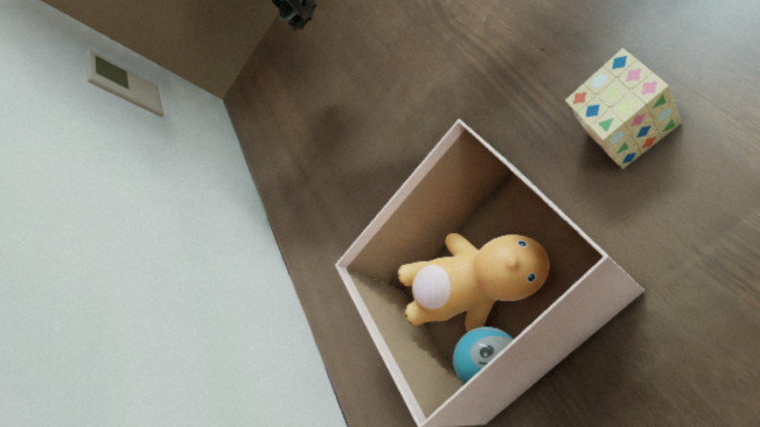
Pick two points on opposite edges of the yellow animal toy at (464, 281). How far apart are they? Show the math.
Actual size ≈ 13.5 cm
Endpoints: (407, 319), (530, 238)
Size in the image = √((530 - 407)² + (319 - 238)²) = 147 px
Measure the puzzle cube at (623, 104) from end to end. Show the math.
Actual size ≈ 7.8 cm
Endpoints: (595, 73), (657, 142)
Size in the image = √((657 - 595)² + (142 - 73)²) = 93 px
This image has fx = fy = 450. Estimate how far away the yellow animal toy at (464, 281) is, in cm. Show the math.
Depth = focal length · actual size / size in the image = 450 · 13.5 / 147 = 41.3 cm
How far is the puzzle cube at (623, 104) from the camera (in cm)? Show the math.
Depth = focal length · actual size / size in the image = 450 · 7.8 / 93 = 37.7 cm
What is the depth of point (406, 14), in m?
0.635
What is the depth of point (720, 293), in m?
0.323
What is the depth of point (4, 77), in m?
0.537
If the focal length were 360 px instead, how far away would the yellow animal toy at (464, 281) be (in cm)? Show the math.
Depth = focal length · actual size / size in the image = 360 · 13.5 / 147 = 33.1 cm
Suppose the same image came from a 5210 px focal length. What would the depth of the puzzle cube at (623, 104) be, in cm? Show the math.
Depth = focal length · actual size / size in the image = 5210 · 7.8 / 93 = 437.0 cm
